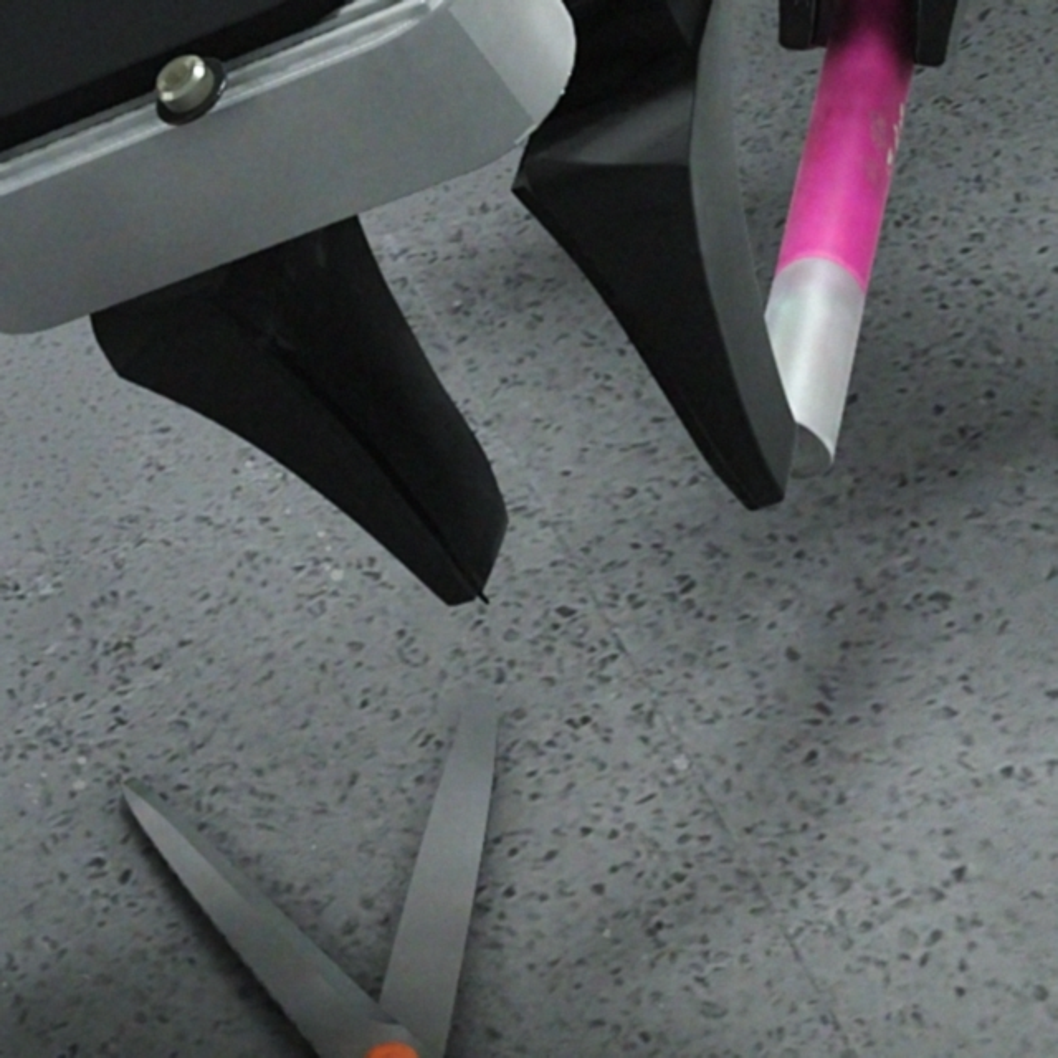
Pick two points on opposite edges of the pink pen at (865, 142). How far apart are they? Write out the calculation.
Real size ≈ 1.5 cm
Edges: (808, 130), (897, 149)
Size in the image = √((897 − 808)² + (149 − 130)²) = 91 px
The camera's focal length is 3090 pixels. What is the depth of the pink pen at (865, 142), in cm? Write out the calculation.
Distance = focal length × real size ÷ size in the image = 3090 × 1.5 ÷ 91 = 50.9 cm
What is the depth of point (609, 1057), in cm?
50.9
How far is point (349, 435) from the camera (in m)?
0.431
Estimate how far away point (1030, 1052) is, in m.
0.504
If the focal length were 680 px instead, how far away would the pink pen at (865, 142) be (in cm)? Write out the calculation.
Distance = focal length × real size ÷ size in the image = 680 × 1.5 ÷ 91 = 11.2 cm
